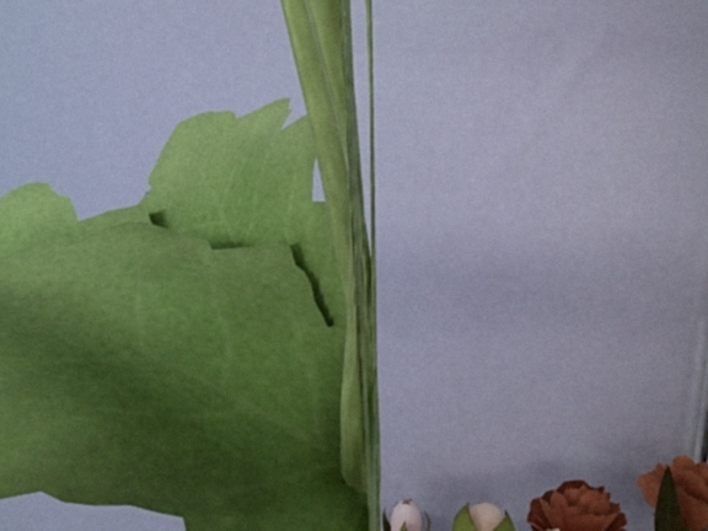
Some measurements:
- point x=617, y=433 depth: 447 mm
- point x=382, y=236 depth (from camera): 423 mm
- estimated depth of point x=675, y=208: 415 mm
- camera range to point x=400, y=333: 436 mm
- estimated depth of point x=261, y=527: 44 mm
